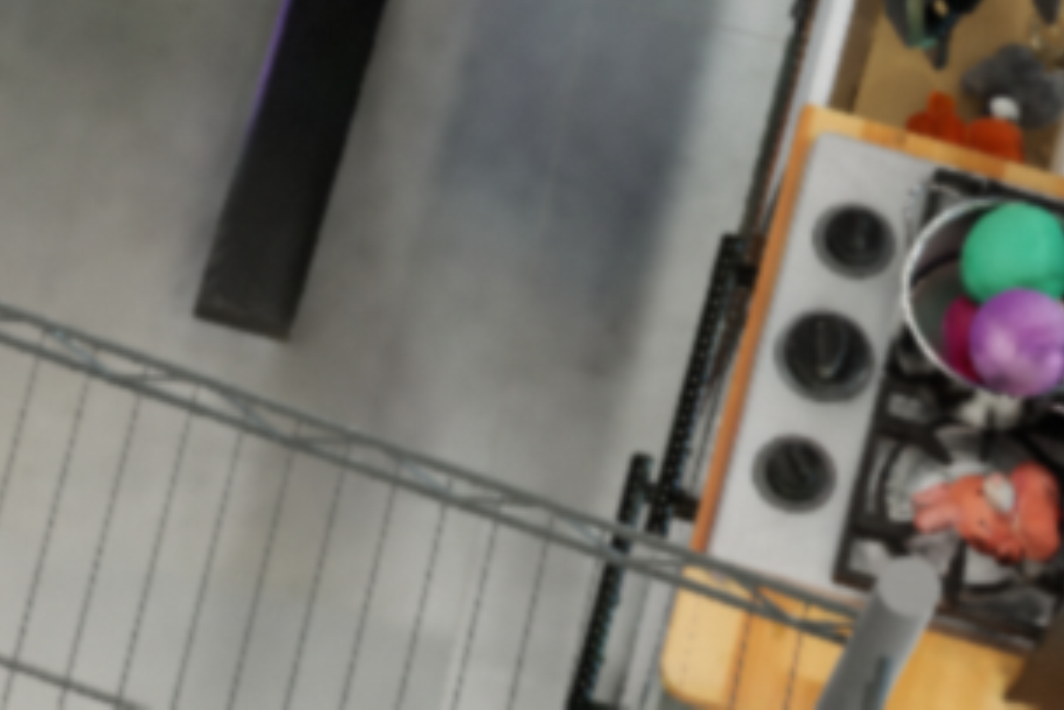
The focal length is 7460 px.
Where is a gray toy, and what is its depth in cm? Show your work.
Location: (1006, 96)
Edge pixels: (987, 59), (1053, 125)
Size in pixels = sqrt((1053 - 987)^2 + (125 - 59)^2) = 93 px
Physical size ≈ 6.1 cm
Distance from the camera = focal length * physical size / size in pixels = 7460 * 6.1 / 93 = 489.3 cm
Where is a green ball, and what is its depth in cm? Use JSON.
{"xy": [1030, 264], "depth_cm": 437.3}
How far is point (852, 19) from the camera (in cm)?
465.9
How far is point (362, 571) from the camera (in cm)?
496.7
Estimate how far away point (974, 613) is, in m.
4.369
